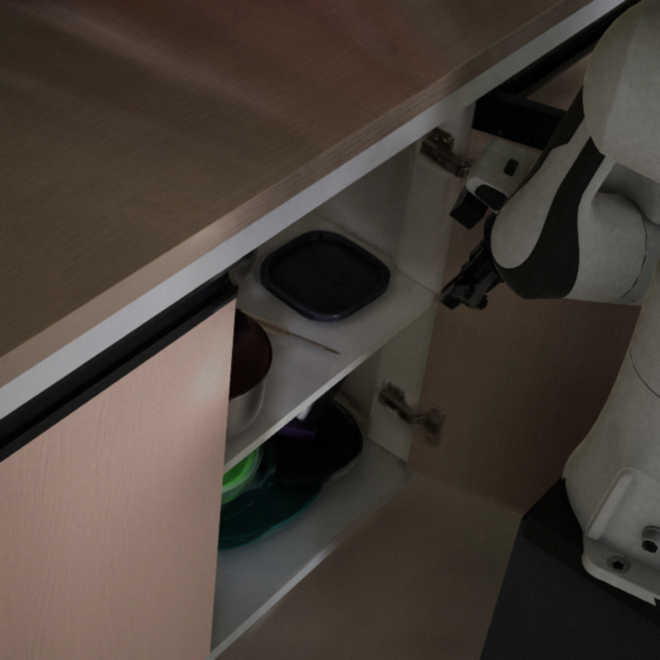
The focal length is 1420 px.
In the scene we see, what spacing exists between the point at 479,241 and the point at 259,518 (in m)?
0.461

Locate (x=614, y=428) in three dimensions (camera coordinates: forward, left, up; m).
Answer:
(0.968, -0.194, -0.067)

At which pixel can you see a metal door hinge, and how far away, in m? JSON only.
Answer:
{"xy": [391, 400], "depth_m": 1.811}

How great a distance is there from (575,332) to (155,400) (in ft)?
1.898

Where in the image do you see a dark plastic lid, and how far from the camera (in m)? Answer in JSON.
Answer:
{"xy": [321, 258], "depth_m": 1.706}

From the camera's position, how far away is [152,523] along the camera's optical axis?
4.465 feet

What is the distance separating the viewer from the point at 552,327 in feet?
5.361

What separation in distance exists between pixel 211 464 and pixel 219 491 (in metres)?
0.056

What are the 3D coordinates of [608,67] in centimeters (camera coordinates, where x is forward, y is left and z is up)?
(80.0, -15.7, 14.8)

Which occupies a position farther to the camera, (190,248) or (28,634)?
(28,634)

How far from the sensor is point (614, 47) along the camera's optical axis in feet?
2.623

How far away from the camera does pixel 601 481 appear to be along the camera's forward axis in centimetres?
97.9

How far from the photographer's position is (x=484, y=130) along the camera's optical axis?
4.950 feet

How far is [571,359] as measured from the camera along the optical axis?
1.651 m

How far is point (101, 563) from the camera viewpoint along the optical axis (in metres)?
1.319

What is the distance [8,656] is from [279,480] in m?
0.606

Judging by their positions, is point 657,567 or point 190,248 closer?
point 657,567

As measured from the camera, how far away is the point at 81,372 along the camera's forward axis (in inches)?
45.39

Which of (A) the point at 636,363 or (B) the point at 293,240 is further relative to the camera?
(B) the point at 293,240
